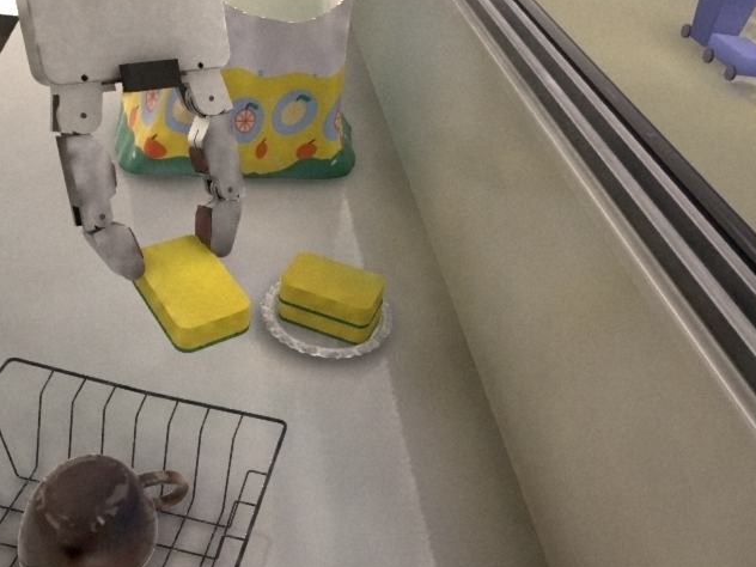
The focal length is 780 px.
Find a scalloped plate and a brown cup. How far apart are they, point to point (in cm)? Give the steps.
Scalloped plate: pixel (286, 335), depth: about 85.4 cm
Brown cup: pixel (108, 529), depth: about 58.2 cm
Gap across the image: about 14.9 cm
Depth gap = 85.4 - 58.2 = 27.2 cm
Straight-line distance = sqrt(gap across the image^2 + depth gap^2) = sqrt(14.9^2 + 27.2^2) = 31.0 cm
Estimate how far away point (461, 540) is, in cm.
71.0
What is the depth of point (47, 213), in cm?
99.5
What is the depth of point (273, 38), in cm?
96.6
